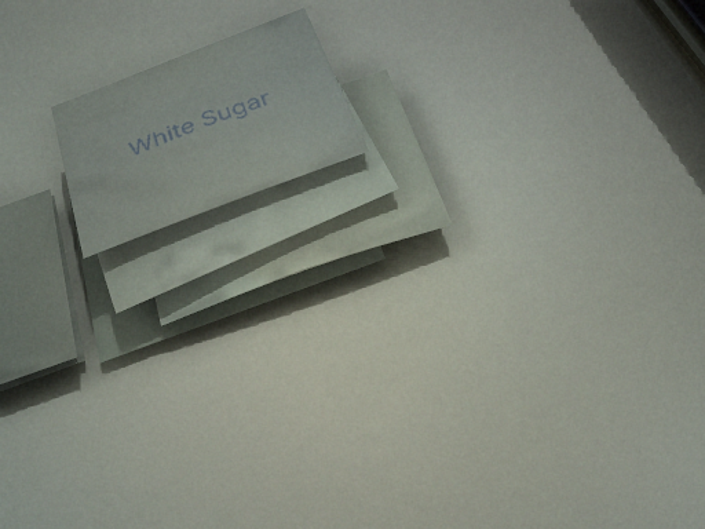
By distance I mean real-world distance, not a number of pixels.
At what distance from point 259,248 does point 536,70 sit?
0.08m

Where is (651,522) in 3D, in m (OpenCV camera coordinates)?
(0.053, 0.045, 0.207)

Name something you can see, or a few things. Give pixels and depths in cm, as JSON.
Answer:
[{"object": "sugar sachet", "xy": [285, 126], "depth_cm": 25.6}]

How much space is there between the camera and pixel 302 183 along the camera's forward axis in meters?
0.25

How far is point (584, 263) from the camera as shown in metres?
0.24

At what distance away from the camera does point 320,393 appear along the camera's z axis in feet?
0.78

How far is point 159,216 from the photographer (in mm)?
249

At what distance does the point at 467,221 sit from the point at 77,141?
0.09 metres

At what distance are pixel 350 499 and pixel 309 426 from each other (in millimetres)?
18

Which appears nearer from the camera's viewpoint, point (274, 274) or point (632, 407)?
point (632, 407)

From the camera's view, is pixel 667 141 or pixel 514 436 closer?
pixel 514 436

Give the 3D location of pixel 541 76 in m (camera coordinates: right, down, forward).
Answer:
(0.044, -0.044, 0.274)

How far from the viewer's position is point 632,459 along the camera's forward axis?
0.21 m

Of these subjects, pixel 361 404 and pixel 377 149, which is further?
pixel 377 149

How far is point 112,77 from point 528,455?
0.15 m

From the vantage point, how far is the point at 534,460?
0.22m

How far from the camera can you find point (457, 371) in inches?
9.18

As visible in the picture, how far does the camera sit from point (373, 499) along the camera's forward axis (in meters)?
0.22
